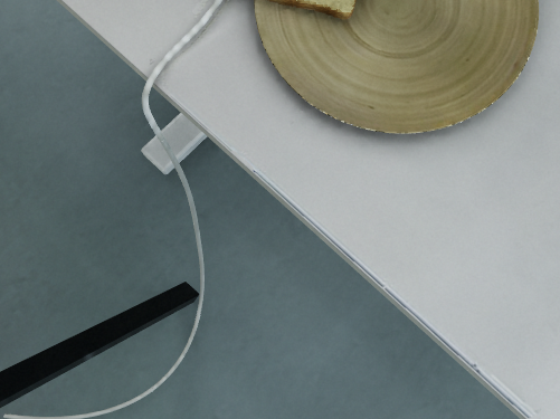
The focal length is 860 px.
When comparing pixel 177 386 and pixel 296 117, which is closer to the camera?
pixel 296 117

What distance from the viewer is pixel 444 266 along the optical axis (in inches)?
33.24

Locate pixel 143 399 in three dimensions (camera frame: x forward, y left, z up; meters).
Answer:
(1.551, 0.229, -0.322)

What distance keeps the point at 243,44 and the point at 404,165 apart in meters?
0.21

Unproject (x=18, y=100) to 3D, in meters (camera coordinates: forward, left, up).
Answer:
(1.696, 0.495, 0.212)

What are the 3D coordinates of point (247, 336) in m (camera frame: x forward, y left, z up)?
(1.568, 0.054, -0.223)

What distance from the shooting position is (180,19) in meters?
0.92

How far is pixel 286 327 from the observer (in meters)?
1.57

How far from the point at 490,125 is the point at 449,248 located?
139mm

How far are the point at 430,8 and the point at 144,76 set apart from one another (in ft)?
1.03

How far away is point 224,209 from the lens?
1.63 metres

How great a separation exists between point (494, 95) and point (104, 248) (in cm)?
94.5

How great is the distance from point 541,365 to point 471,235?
0.14m

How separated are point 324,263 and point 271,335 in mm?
160

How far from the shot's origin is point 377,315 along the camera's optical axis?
156.6cm

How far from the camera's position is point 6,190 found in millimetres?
1653

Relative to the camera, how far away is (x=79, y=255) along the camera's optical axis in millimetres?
1617

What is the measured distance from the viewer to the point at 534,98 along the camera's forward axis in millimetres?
883

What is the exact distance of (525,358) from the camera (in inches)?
32.27
